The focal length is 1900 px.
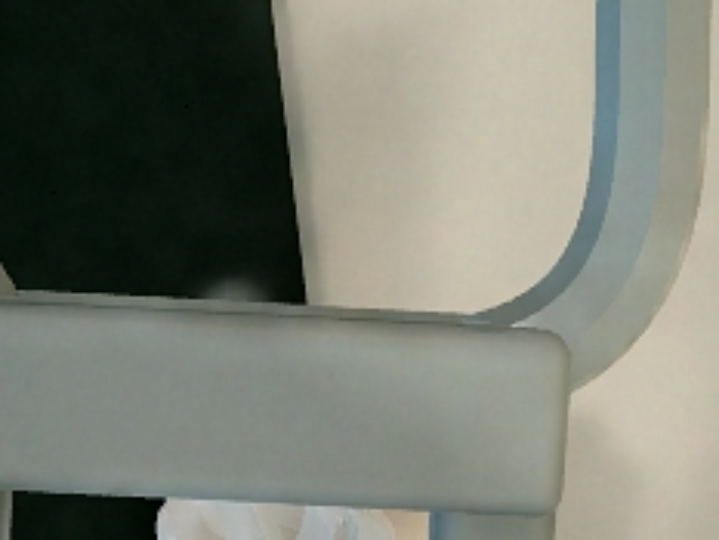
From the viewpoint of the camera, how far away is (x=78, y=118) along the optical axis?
22.5 centimetres

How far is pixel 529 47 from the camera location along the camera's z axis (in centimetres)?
23.1

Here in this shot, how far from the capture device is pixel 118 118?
0.740 ft

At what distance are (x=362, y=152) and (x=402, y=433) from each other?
0.320 feet

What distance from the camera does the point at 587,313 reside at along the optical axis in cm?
13.8

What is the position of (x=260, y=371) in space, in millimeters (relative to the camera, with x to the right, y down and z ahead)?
(-7, 7, 136)

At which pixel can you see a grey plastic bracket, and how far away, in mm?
(155, 415), 136 mm

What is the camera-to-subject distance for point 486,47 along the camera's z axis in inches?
9.09

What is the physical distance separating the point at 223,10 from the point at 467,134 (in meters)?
0.033

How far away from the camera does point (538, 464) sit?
5.42 inches

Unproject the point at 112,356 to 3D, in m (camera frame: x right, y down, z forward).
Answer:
(-0.018, 0.006, 0.135)

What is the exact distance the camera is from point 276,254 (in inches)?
8.98

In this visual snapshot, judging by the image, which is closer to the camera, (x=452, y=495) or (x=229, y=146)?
(x=452, y=495)

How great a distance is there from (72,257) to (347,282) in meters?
0.033

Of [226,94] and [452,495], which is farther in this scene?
[226,94]

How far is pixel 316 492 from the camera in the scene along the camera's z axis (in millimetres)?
137
